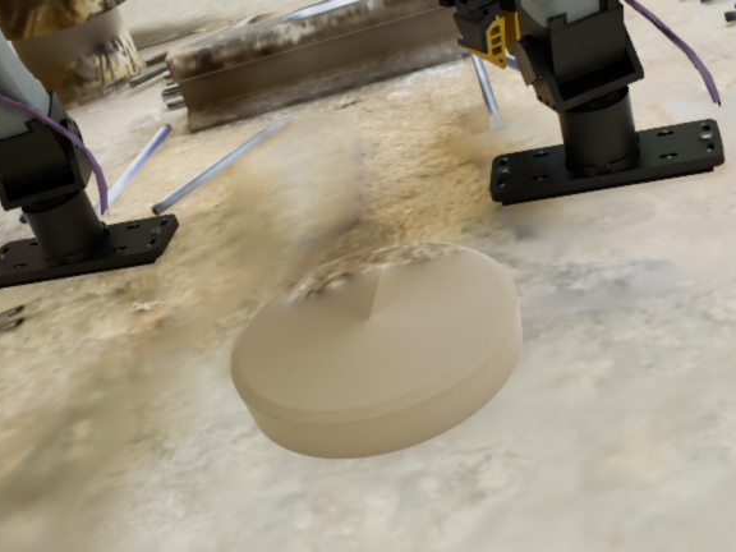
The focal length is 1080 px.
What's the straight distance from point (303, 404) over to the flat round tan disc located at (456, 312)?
about 12.8 centimetres
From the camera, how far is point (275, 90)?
about 129.2 centimetres
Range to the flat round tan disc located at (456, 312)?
about 75.7 centimetres
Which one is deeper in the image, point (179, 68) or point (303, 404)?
point (179, 68)
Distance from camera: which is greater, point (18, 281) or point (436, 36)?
point (436, 36)
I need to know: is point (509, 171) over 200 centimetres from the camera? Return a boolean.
false
